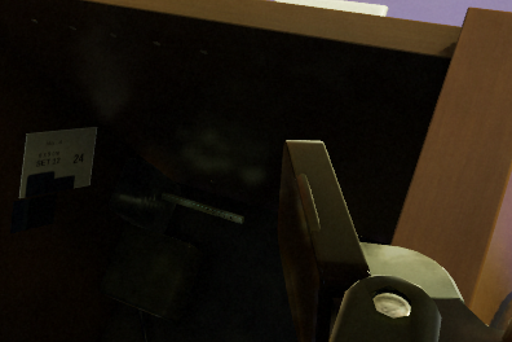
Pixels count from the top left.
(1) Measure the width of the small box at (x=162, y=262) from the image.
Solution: The width of the small box at (x=162, y=262) is 80 millimetres.
